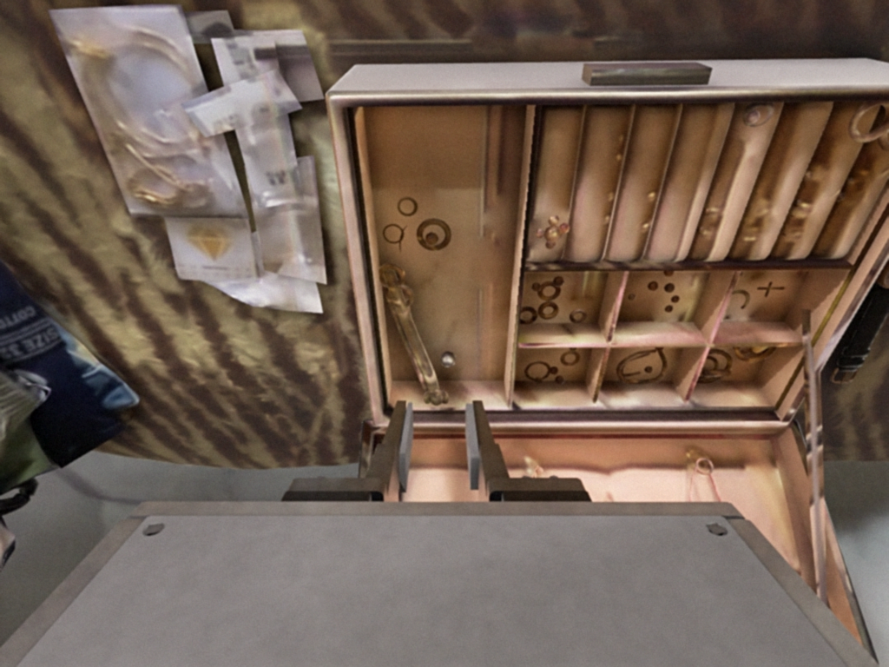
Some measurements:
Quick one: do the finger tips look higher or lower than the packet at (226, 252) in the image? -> lower
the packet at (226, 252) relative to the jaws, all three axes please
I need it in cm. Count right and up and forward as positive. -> (-10.4, +6.5, +4.6)
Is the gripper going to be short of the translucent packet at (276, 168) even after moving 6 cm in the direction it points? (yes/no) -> no
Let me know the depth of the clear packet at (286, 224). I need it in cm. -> 22.5
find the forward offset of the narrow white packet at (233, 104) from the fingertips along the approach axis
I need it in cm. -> 1.9
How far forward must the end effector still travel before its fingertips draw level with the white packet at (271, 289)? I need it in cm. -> 5.6
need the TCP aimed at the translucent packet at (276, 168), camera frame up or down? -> up
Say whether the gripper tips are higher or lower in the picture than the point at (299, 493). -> higher
